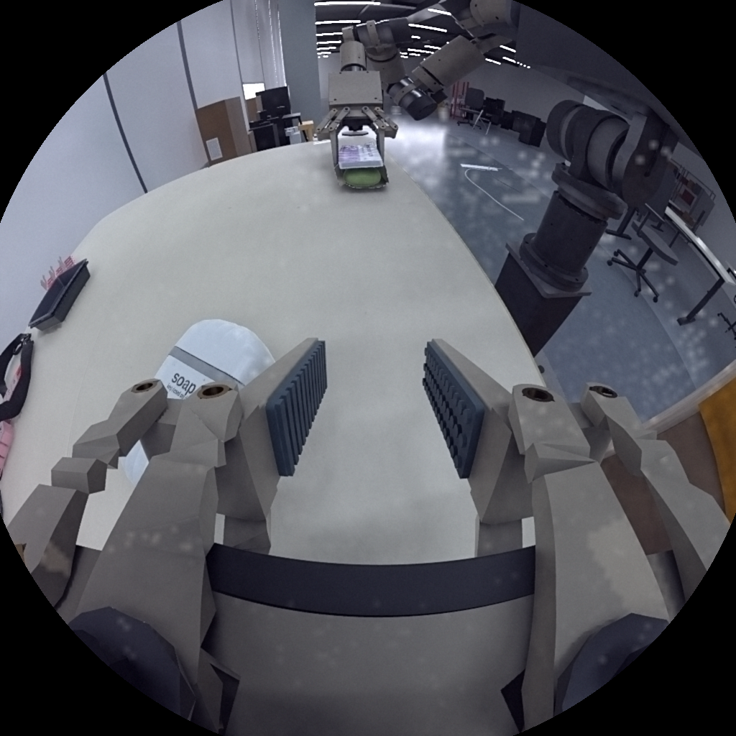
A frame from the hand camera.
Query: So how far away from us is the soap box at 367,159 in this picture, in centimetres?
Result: Roughly 27.9 centimetres from the viewpoint.
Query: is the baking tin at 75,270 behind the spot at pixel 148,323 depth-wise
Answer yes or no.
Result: yes
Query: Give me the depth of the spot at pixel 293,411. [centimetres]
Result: It's roughly 6.1 centimetres from the lens.
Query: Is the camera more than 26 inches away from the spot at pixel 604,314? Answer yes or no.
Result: yes
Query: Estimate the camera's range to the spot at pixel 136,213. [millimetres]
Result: Roughly 356 millimetres.
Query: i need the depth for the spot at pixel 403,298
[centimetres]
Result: It's 19.7 centimetres away.
